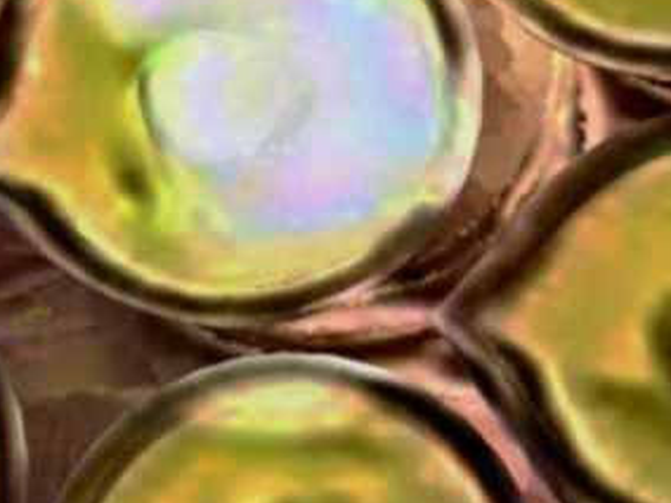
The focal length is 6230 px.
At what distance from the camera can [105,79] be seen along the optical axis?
2.894ft

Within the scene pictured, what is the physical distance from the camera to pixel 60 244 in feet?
2.857

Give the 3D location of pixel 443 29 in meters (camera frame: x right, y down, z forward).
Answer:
(0.015, -0.031, 0.883)

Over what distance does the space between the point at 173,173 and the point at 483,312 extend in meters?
0.048

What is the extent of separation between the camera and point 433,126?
0.880 metres

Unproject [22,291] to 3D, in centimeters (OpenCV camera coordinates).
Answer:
(-4.5, 0.6, 89.8)

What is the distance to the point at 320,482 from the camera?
86.4cm

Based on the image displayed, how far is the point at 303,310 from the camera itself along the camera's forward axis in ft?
2.852

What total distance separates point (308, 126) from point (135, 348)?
0.043 metres

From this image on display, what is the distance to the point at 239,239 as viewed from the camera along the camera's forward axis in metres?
0.875

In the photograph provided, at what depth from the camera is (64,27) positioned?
0.885 m

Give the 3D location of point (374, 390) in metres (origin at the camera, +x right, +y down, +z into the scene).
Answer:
(0.005, 0.019, 0.865)

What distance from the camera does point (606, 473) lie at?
864mm

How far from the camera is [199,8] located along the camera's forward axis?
88.6 cm
